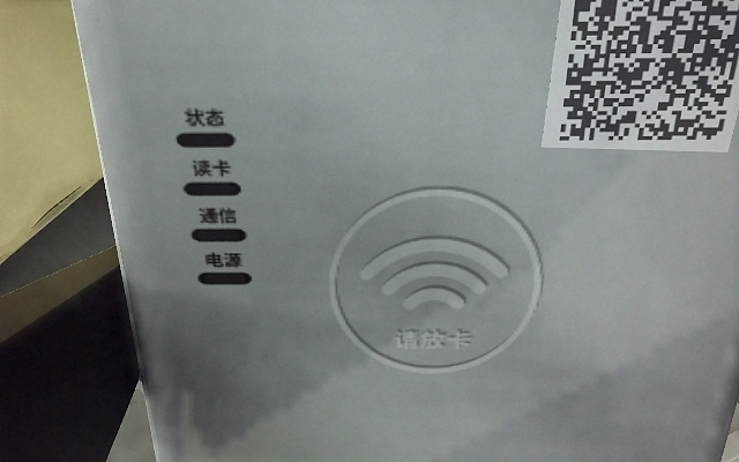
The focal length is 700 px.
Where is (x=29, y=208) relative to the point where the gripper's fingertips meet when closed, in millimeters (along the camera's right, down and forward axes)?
(-101, -12, 77)

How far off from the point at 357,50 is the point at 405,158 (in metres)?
0.014

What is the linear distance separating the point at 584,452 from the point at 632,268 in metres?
0.030

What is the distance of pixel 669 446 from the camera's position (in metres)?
0.099

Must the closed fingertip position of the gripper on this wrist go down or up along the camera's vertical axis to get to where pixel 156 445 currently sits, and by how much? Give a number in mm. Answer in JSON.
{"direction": "down", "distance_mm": 25}

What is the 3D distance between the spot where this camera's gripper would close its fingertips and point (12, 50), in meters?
0.123

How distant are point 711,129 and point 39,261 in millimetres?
319

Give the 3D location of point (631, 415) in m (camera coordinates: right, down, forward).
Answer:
(0.036, 0.026, 0.097)

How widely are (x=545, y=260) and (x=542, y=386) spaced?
1.9 cm

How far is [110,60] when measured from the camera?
0.077 metres

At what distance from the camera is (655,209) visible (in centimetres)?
8.4

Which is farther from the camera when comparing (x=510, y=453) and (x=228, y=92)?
(x=510, y=453)

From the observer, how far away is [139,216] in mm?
85

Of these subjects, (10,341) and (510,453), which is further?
(510,453)

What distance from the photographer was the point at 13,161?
0.597 ft

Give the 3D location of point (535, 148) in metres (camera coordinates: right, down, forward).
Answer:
(0.019, -0.010, 0.081)

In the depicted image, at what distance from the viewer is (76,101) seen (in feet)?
0.572

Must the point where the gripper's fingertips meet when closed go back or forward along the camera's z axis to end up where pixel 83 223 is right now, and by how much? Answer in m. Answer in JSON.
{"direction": "forward", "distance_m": 0.211}

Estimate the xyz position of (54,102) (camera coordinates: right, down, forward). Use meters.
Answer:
(-0.079, -0.032, 0.175)

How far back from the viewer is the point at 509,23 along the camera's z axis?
75 mm

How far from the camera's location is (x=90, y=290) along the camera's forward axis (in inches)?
3.40

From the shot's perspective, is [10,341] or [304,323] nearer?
[10,341]

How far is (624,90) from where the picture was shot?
0.254ft

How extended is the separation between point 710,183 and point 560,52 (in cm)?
2.5
